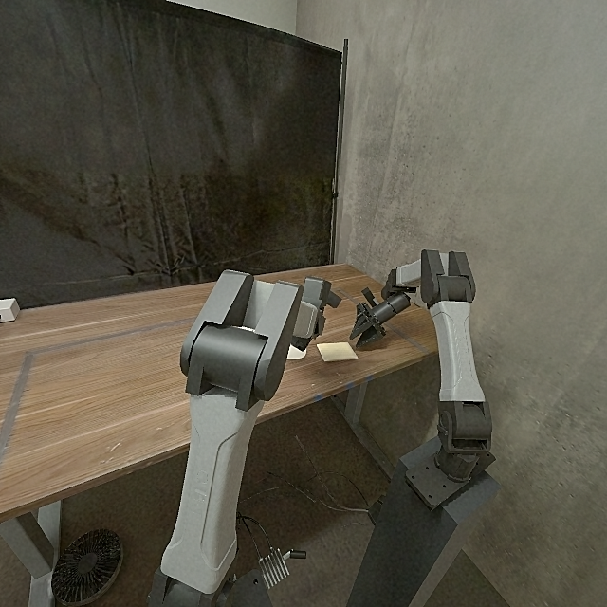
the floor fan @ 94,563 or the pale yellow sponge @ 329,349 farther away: the floor fan
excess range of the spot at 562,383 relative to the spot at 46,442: 9.8 inches
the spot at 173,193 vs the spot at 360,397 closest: the spot at 173,193
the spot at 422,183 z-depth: 44.8 inches
